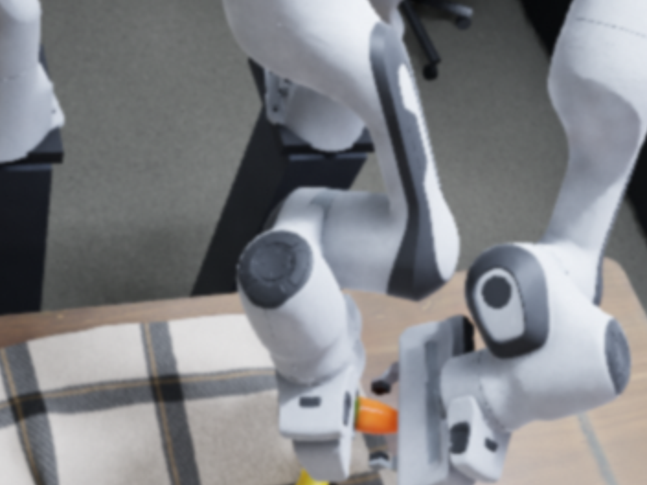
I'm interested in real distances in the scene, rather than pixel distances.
The distance separating the spot at (412, 230) and the spot at (57, 155) is roughly 620 mm.
The picture puts the spot at (493, 318) at a depth of 769 mm.
Measured point to point, the spot at (155, 243) and the spot at (449, 293) are 1112 mm apart.
The estimated depth of the spot at (208, 105) from the camera is 2471 mm.
The z-distance from the camera to the spot at (449, 293) is 1235 mm.
The picture puts the spot at (57, 155) at a depth of 1122 mm.
